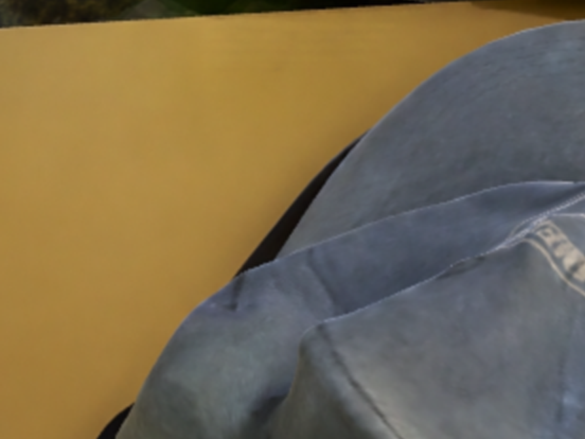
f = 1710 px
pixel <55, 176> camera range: 52.2 centimetres
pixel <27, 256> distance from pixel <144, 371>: 5.7 centimetres
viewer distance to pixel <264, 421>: 34.5 centimetres
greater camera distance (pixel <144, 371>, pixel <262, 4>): Pixel <262, 4>
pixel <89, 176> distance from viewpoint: 52.1 centimetres
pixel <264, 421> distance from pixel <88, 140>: 20.4 centimetres
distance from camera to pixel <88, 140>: 53.0 centimetres
